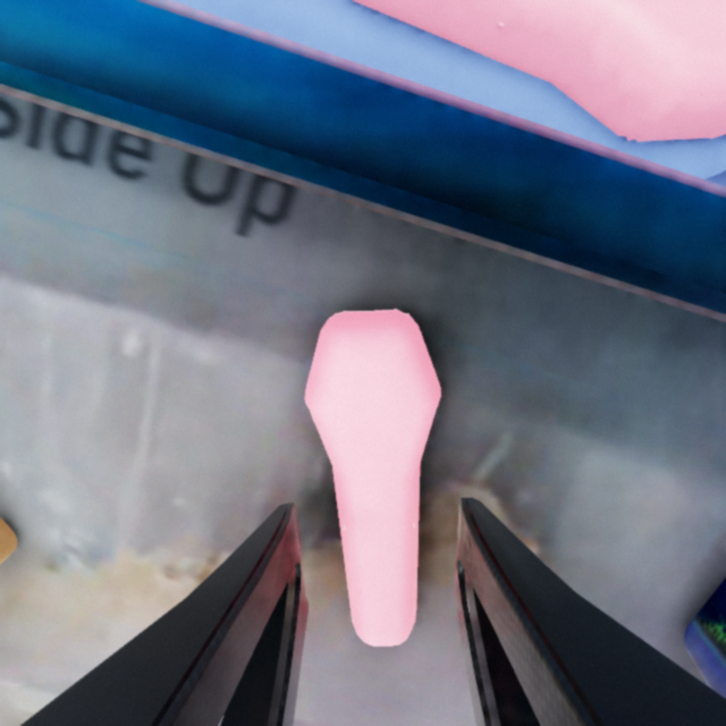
Of pixel (x=188, y=448) and pixel (x=222, y=651), the one with the larger depth is pixel (x=188, y=448).
Of pixel (x=693, y=81) and pixel (x=92, y=236), the one with the larger depth is pixel (x=92, y=236).
Of pixel (x=712, y=486) and pixel (x=330, y=41), the one with the larger depth is pixel (x=712, y=486).
The photo places pixel (x=67, y=320) at a depth of 0.090 meters.
Measured point to point, pixel (x=188, y=448) and pixel (x=222, y=651) are 0.055 meters apart.
